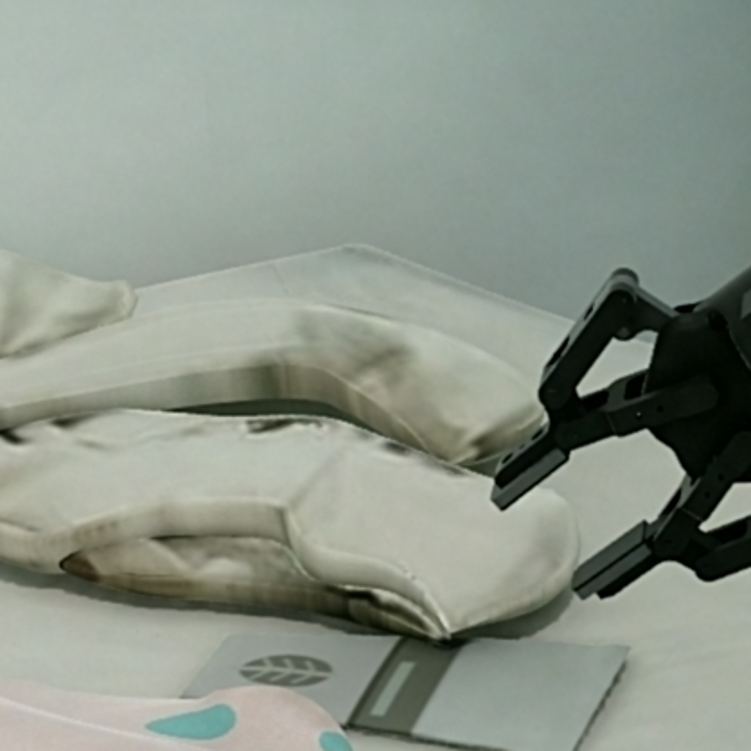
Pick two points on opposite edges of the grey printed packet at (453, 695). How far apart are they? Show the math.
True span: about 20.7 cm
Edges: (188, 684), (599, 702)
Span in pixels = sqrt((599 - 188)^2 + (702 - 684)^2) = 411 px
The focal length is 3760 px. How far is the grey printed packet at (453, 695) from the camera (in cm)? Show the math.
Distance = focal length * true span / span in pixels = 3760 * 20.7 / 411 = 189.4 cm
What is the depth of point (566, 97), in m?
2.77
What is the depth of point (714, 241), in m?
2.93
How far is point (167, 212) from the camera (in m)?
2.51
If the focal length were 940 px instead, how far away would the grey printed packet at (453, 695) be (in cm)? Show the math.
Distance = focal length * true span / span in pixels = 940 * 20.7 / 411 = 47.3 cm
